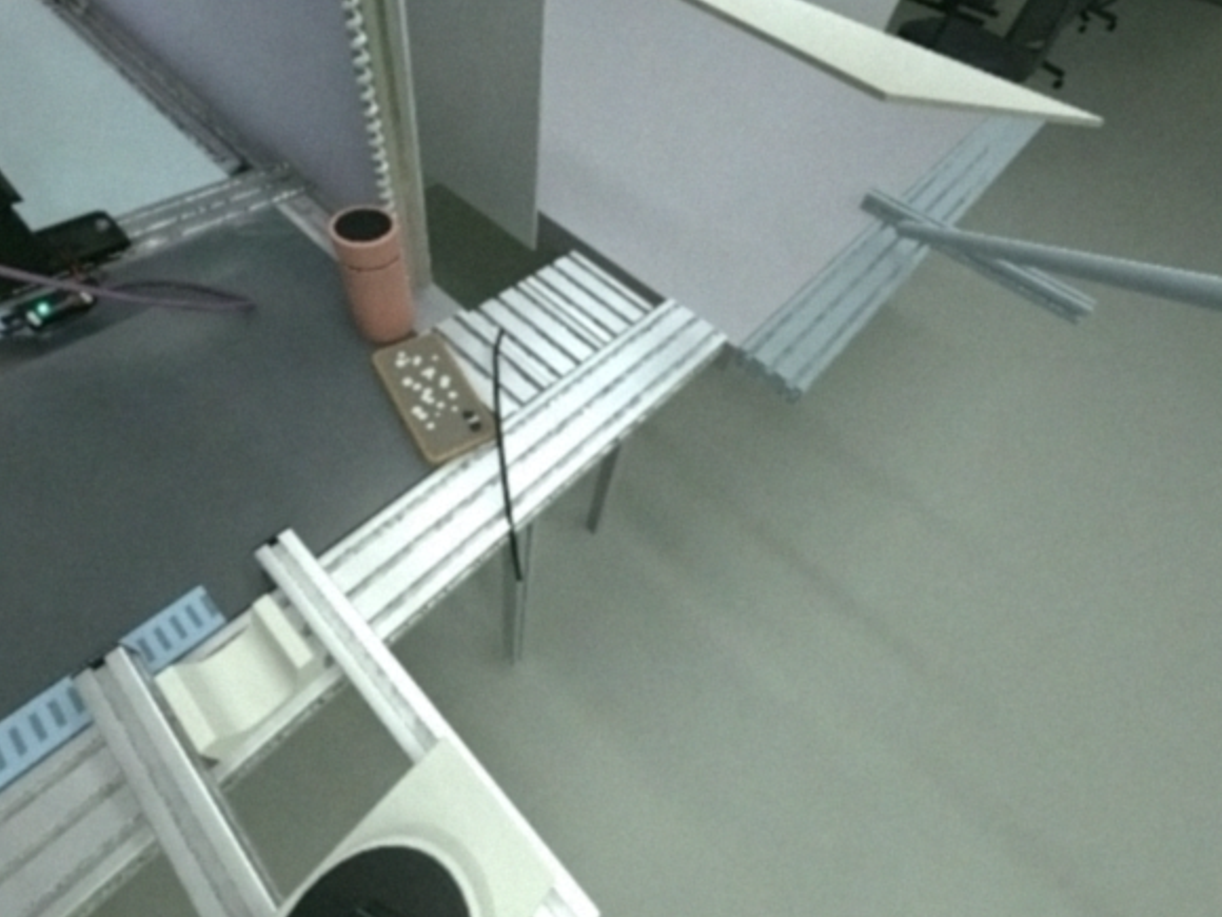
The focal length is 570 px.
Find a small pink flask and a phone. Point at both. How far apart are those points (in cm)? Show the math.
Small pink flask: at (386, 287), depth ≈ 56.3 cm
Phone: at (449, 414), depth ≈ 55.9 cm
Gap across the image ≈ 13.9 cm
Depth gap = 56.3 − 55.9 = 0.4 cm
Straight-line distance = √(gap across the image² + depth gap²) = √(13.9² + 0.4²) = 13.9 cm
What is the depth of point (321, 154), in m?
0.71
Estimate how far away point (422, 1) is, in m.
0.73
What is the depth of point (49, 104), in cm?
81.5
